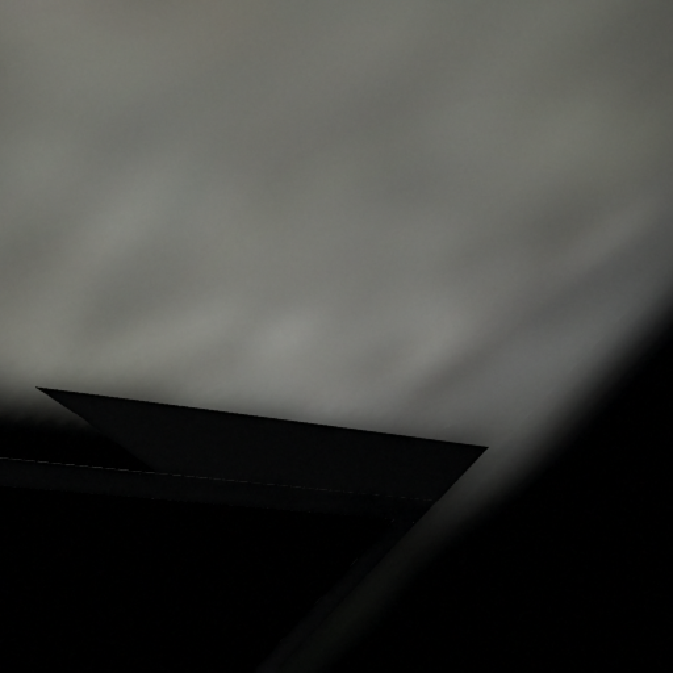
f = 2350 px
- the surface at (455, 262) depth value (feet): 8.3
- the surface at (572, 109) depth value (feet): 8.0
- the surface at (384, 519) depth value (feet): 9.5
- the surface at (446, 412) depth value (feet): 9.1
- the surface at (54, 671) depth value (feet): 8.9
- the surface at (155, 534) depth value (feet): 8.6
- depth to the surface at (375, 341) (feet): 8.4
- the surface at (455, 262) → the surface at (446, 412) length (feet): 1.0
